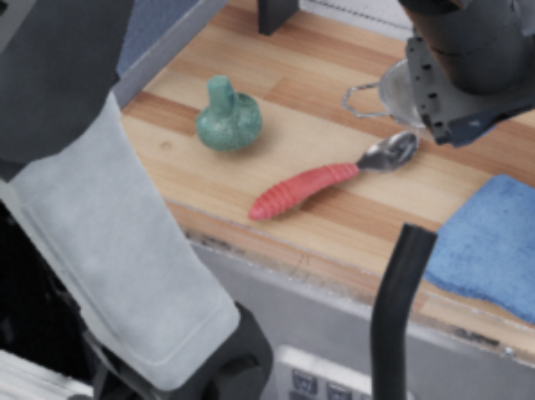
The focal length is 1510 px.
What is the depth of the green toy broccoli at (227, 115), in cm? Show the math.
Physical size: about 4.2 cm
Opposite edges: (204, 108), (261, 125)
Apparent size = sqrt((261 - 204)^2 + (125 - 108)^2) = 59 px
Depth = focal length * physical size / apparent size = 1510 * 4.2 / 59 = 107.5 cm
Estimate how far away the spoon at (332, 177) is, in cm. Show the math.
Physical size: about 13.5 cm
Opposite edges: (247, 212), (418, 142)
Apparent size = sqrt((418 - 247)^2 + (212 - 142)^2) = 185 px
Depth = focal length * physical size / apparent size = 1510 * 13.5 / 185 = 110.2 cm
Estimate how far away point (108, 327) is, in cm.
72.1
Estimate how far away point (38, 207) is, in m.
0.625
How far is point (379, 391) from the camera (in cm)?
58.0
